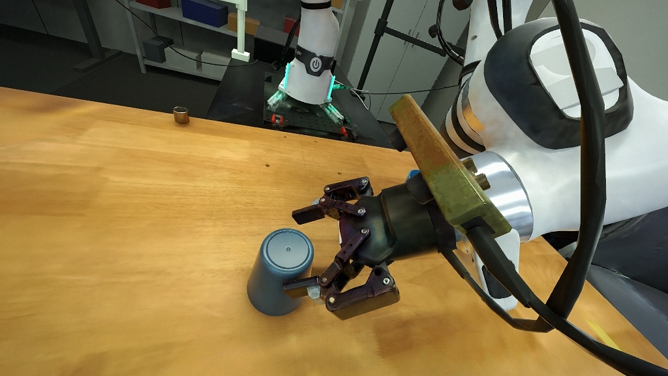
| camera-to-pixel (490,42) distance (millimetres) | 280 |
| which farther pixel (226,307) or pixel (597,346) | pixel (226,307) |
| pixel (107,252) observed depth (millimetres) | 257 |
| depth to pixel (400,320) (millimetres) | 298 |
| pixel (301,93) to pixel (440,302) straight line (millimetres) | 654 |
